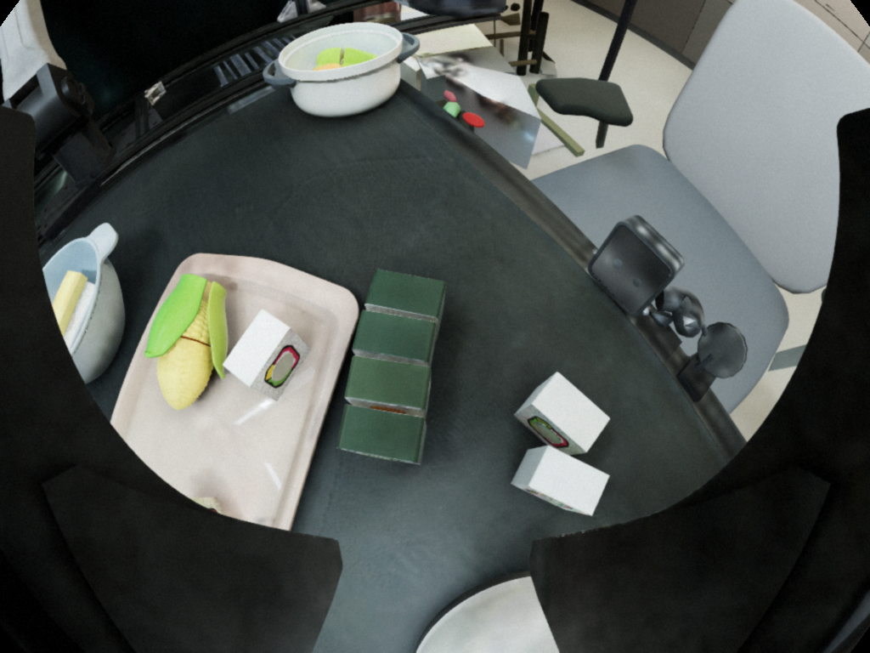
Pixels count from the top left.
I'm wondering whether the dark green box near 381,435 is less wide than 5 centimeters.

yep

